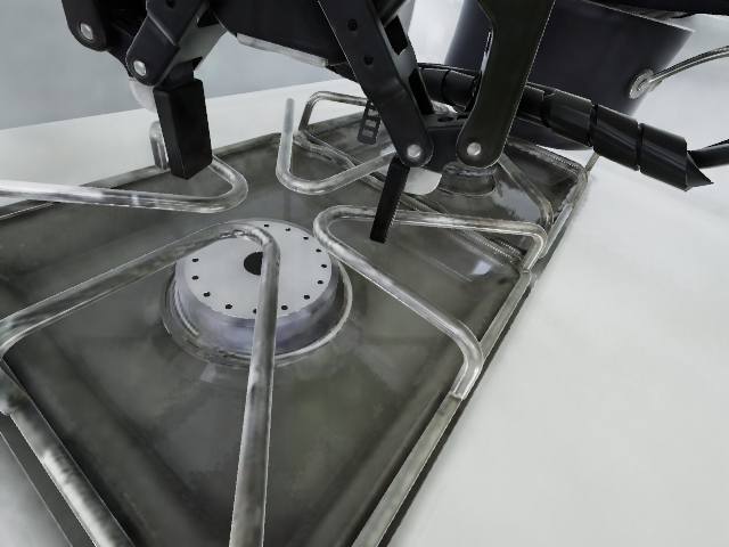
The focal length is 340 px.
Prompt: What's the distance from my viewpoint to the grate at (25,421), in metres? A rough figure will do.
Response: Somewhere near 0.10 metres.

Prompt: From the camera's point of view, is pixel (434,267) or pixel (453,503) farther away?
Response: Probably pixel (434,267).

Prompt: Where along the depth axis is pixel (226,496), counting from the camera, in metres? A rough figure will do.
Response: Roughly 0.12 metres from the viewpoint.

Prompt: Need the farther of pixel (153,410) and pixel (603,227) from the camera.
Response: Pixel (603,227) is more distant.

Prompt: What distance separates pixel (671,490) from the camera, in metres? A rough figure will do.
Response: It's about 0.13 metres away.

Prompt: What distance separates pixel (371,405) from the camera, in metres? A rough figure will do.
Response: Estimated at 0.15 metres.

